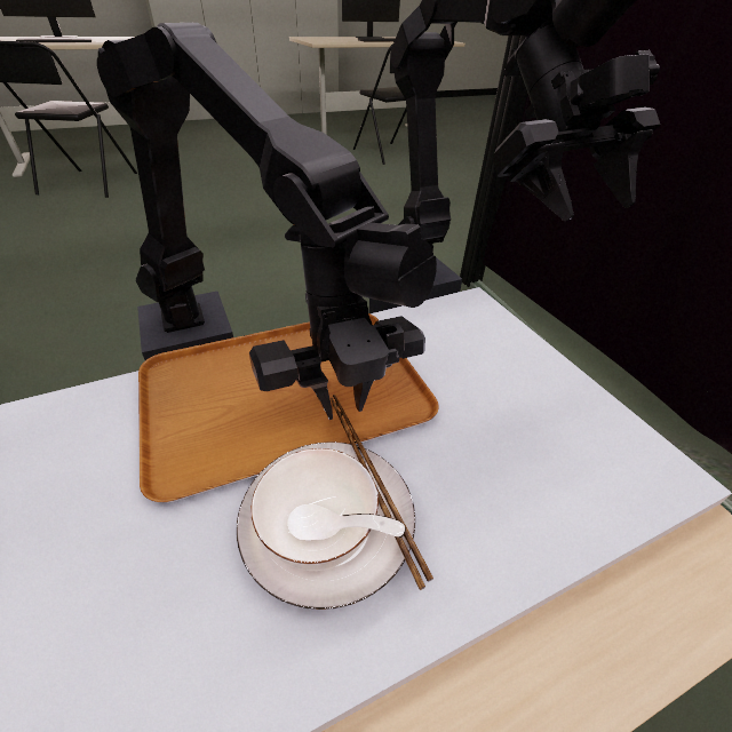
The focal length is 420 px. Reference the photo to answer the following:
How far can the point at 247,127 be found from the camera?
1.195ft

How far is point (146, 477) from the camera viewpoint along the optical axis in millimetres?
475

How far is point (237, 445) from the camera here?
1.698 ft

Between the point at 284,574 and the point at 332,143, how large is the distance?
397mm

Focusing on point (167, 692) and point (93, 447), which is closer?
point (167, 692)

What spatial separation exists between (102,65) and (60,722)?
1.900ft

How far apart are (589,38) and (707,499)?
51.1 cm

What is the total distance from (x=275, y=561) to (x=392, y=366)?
32.3 centimetres

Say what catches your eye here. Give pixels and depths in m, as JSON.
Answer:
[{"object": "white ceramic spoon", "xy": [307, 518], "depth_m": 0.430}, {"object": "brown wooden chopstick", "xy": [410, 539], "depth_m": 0.398}]

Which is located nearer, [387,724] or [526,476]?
[387,724]

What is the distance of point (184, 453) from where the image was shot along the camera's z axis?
50.7 centimetres

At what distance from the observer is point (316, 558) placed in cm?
40.0

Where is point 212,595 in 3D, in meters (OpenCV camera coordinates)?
(-0.144, 0.214, 0.391)

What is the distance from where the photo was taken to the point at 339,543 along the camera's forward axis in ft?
1.357

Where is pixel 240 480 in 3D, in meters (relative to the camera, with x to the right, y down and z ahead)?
(-0.145, 0.133, 0.484)

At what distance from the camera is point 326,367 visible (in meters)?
0.629

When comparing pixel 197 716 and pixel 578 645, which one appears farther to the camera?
pixel 578 645

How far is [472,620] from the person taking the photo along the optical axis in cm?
38.0
